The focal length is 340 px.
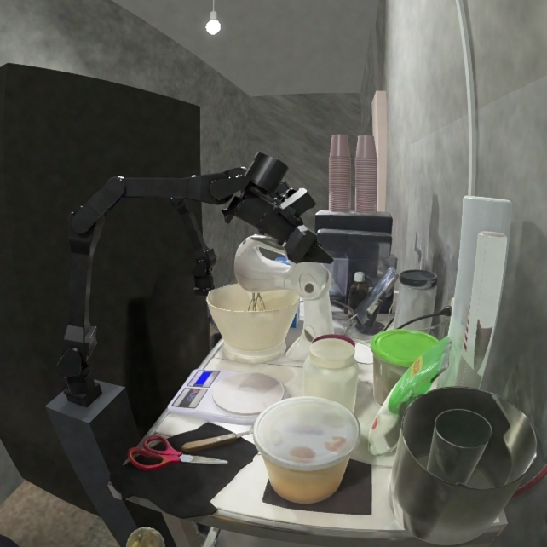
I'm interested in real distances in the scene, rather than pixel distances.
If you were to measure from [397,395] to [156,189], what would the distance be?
0.522 metres

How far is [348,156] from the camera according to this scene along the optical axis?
1.108 meters

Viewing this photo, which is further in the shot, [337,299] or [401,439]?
[337,299]

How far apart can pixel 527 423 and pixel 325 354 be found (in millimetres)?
333

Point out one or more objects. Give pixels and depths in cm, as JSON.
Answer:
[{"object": "black cloth", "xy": [172, 493], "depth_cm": 41.1}, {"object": "red handled scissors", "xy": [167, 456], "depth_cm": 48.0}, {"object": "white stand mixer", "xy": [256, 281], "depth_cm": 80.5}, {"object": "small cup", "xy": [447, 459], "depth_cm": 36.8}]

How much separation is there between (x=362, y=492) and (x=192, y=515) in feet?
0.811

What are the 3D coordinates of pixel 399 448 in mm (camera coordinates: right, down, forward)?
(160, 221, 366)

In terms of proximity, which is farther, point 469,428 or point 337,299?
point 337,299

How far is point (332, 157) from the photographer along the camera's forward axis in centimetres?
111.2

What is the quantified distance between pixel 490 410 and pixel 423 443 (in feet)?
0.403

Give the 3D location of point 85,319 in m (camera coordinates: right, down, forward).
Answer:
(-0.369, 0.090, 0.587)

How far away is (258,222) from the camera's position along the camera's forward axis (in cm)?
61.2

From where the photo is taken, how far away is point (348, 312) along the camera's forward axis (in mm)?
1036

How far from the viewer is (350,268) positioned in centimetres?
104.3

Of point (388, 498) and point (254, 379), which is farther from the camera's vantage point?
point (254, 379)

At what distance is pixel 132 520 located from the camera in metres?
0.651

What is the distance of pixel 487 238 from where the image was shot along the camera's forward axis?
0.383m

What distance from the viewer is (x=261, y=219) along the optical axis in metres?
0.607
